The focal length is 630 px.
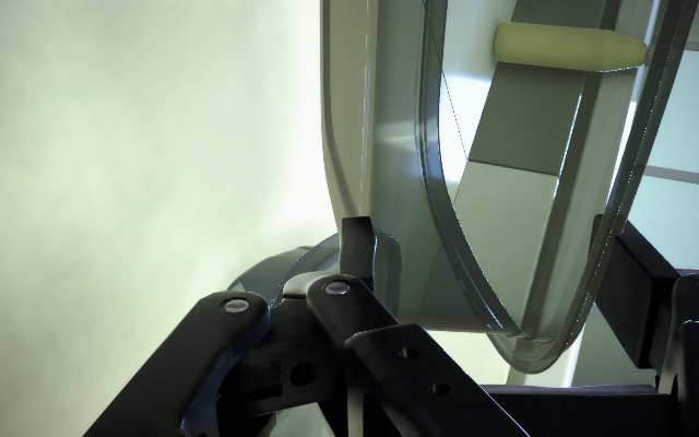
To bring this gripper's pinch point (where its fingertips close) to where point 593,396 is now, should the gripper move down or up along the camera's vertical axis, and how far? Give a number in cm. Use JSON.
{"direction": "down", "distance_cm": 2.0}

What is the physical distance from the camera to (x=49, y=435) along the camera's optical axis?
25.2 cm

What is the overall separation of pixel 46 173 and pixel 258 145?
5.38 inches

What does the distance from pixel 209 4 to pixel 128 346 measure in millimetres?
158

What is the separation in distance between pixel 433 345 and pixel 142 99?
0.20 meters

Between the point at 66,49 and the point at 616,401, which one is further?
the point at 66,49

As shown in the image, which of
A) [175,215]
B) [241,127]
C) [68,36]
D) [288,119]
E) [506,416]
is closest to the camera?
[506,416]

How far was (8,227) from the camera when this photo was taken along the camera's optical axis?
0.708ft

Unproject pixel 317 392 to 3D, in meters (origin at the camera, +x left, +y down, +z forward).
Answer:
(0.006, 0.033, 0.120)

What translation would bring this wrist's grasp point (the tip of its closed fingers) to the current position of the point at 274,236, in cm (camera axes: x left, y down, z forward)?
(7.9, 0.4, 21.5)

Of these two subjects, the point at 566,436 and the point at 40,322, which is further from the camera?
the point at 40,322

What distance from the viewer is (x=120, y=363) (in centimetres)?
28.2

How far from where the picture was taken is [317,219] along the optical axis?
433mm

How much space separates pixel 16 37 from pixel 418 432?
191mm

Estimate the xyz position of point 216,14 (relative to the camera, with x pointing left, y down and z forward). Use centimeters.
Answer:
(6.1, -9.4, 29.3)

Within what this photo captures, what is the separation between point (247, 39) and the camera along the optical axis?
318 millimetres

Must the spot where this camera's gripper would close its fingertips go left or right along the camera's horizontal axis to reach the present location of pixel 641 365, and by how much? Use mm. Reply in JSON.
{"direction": "right", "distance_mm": 28}

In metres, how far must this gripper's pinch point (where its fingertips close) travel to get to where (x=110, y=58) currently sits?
0.16

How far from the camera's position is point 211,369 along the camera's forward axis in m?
0.10

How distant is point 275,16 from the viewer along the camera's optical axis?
0.34m

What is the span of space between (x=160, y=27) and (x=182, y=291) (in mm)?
125

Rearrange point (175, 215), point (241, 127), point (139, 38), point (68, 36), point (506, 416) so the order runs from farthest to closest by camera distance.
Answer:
point (241, 127)
point (175, 215)
point (139, 38)
point (68, 36)
point (506, 416)

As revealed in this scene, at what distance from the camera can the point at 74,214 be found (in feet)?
0.79

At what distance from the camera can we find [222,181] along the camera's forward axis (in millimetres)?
323

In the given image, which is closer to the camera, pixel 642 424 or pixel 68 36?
pixel 642 424

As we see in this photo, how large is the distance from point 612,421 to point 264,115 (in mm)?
284

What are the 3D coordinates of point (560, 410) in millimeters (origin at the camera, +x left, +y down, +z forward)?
(-30, 28, 91)
